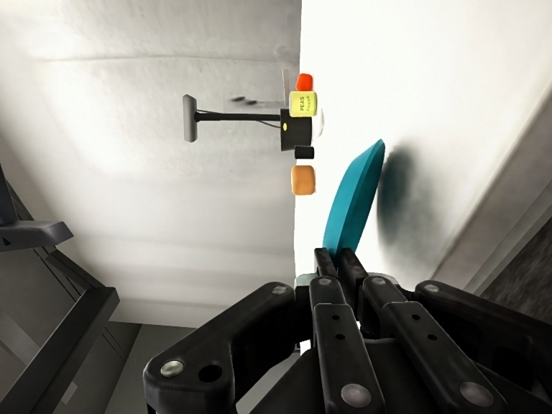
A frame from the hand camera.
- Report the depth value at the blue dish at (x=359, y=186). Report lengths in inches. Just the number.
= 6
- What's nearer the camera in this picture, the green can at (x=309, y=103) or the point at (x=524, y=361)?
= point at (x=524, y=361)
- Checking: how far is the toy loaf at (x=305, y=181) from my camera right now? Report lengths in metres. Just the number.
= 0.61
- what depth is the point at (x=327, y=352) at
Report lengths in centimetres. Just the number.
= 8
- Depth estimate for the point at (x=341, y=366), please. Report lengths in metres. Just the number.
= 0.07
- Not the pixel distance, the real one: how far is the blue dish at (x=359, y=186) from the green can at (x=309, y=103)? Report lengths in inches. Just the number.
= 18
